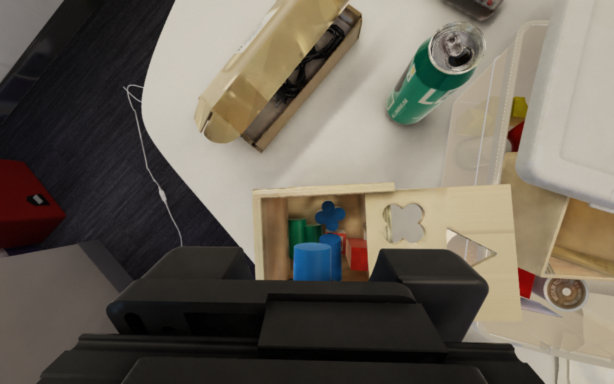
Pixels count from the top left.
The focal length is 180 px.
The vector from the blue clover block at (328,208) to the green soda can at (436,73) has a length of 19.4 cm.
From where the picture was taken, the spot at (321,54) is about 28.9 cm away.
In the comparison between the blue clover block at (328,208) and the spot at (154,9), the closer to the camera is the blue clover block at (328,208).
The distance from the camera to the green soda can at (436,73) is 19.1 cm.
